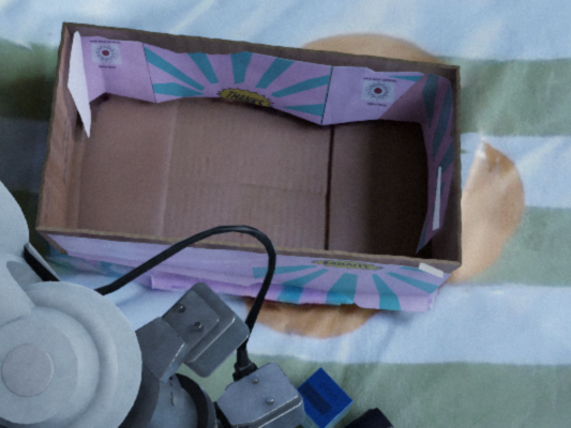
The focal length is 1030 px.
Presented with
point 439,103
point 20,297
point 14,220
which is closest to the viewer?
point 20,297

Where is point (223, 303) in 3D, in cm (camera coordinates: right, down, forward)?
(-3.7, 5.3, 61.6)

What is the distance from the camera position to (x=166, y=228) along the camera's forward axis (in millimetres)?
868

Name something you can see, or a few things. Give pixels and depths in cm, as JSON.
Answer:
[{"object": "cardboard box", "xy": [311, 154], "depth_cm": 90.0}]

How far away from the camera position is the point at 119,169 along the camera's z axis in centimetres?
88.1

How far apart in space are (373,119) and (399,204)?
7.9 centimetres

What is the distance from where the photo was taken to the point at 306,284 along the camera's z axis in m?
0.848

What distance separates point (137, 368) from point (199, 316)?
65mm

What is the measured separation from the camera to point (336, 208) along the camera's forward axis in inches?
34.90

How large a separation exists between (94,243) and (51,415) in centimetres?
28.8

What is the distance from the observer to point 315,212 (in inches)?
34.79

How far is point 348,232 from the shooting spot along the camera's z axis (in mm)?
880

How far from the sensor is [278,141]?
0.901 m

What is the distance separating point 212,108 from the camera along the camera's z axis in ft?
2.972

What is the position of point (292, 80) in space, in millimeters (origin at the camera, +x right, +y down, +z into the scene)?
(6, -112, 866)

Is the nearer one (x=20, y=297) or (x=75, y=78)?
(x=20, y=297)

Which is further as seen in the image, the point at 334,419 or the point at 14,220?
the point at 334,419
